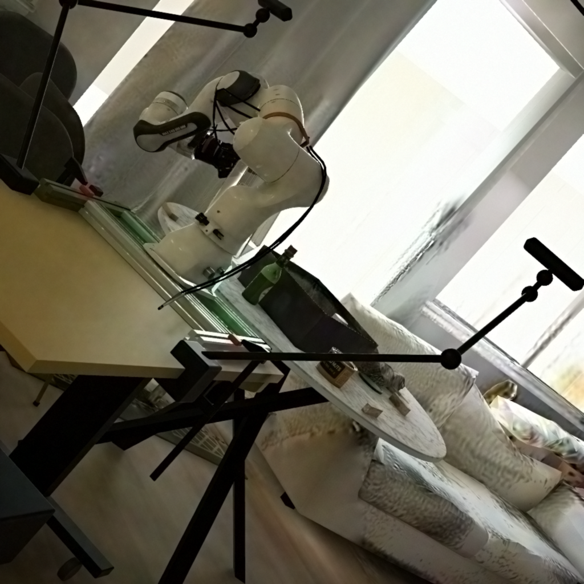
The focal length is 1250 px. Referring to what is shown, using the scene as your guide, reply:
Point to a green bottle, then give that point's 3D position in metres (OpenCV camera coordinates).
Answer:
(271, 276), at (-0.051, -0.038, 3.146)

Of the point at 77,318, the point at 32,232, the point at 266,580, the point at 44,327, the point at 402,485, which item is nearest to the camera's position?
the point at 44,327

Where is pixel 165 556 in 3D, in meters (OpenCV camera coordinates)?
(-0.356, 0.746, 3.512)

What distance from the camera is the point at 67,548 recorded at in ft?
10.24

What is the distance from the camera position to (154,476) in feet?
8.78

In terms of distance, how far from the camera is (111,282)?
248.8 centimetres

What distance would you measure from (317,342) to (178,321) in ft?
2.05

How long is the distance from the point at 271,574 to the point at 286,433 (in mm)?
797

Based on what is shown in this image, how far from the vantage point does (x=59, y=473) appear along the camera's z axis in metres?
3.00

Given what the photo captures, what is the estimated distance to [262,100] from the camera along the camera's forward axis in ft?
9.73

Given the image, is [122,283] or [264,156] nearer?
[122,283]

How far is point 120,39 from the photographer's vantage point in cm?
435.7

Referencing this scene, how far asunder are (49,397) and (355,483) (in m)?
1.25

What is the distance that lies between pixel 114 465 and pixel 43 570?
85.7cm

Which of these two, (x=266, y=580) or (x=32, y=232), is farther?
(x=266, y=580)

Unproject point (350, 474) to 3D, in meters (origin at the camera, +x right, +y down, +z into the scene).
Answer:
(0.211, 0.661, 4.510)

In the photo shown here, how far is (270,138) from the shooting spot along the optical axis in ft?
8.96

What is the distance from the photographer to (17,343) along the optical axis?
1.85 m
